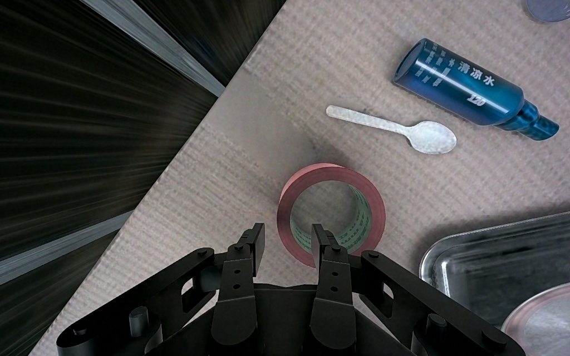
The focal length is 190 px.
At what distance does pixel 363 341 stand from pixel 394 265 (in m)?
0.05

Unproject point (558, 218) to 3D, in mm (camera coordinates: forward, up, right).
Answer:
(203, -43, 285)

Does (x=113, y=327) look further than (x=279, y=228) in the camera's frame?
No

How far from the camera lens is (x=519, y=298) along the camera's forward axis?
0.24 m

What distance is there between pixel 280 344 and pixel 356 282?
0.193 ft

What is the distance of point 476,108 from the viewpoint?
17.8 centimetres

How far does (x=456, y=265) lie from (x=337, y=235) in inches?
5.76

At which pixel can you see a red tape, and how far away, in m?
(371, 209), 0.180 m

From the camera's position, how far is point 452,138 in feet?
0.67

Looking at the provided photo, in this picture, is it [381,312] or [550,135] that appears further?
[550,135]

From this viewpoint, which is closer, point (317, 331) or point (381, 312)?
point (317, 331)

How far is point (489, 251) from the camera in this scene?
22.8 cm

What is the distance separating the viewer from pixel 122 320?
64mm

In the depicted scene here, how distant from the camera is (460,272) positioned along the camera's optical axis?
23.2 centimetres

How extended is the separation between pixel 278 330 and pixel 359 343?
0.02m

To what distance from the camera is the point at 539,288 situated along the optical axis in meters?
0.23

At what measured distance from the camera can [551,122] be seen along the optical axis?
0.592ft

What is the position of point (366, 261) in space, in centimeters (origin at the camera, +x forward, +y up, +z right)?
(9.8, -4.2, 4.1)

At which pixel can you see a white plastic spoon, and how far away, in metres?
(420, 135), 0.212 metres

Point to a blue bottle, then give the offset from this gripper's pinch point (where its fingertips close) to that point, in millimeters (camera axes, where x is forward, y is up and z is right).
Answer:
[492,105], offset (24, 110, 181)
